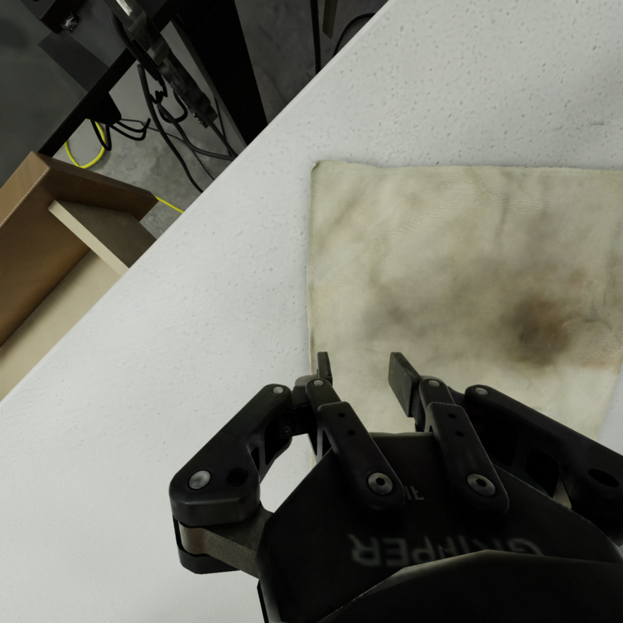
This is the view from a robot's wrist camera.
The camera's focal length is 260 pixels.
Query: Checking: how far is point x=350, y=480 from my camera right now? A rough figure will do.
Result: About 7 centimeters.
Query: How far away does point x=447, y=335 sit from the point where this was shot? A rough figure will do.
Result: About 22 centimeters.
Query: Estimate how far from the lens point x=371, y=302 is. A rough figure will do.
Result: About 21 centimeters.
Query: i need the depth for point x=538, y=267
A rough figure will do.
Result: About 21 centimeters.
